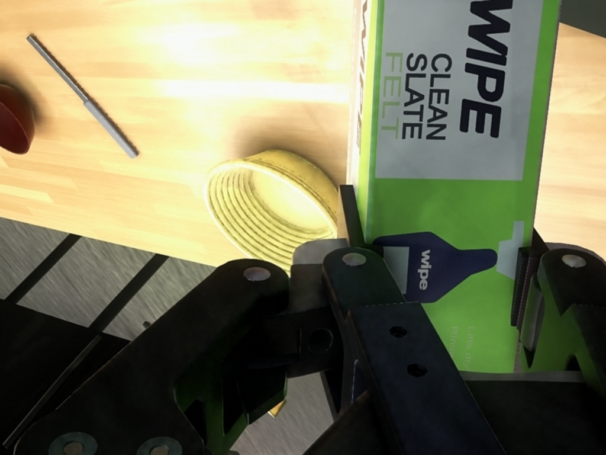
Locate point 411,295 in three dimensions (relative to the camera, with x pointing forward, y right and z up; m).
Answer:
(0.141, 0.023, -0.014)

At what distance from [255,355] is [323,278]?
19mm

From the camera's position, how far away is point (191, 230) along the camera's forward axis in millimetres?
1137

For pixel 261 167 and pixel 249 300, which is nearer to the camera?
pixel 249 300

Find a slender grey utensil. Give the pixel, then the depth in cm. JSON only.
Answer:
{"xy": [125, 145], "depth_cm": 103.2}

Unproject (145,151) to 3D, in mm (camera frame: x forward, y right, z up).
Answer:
(1033, -242, 116)

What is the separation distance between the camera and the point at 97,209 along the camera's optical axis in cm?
126.2

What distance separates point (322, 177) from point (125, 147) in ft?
1.184

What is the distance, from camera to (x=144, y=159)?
1.049 m

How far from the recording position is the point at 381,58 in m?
0.127

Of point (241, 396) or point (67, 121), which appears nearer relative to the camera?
point (241, 396)

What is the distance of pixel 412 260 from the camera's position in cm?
13.9

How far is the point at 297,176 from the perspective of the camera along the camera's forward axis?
2.647 ft

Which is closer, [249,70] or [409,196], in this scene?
[409,196]

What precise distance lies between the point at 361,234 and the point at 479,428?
0.065 metres

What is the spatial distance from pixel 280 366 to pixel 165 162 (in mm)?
934

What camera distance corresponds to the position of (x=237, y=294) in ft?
0.379

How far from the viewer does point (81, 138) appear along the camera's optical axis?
43.41 inches
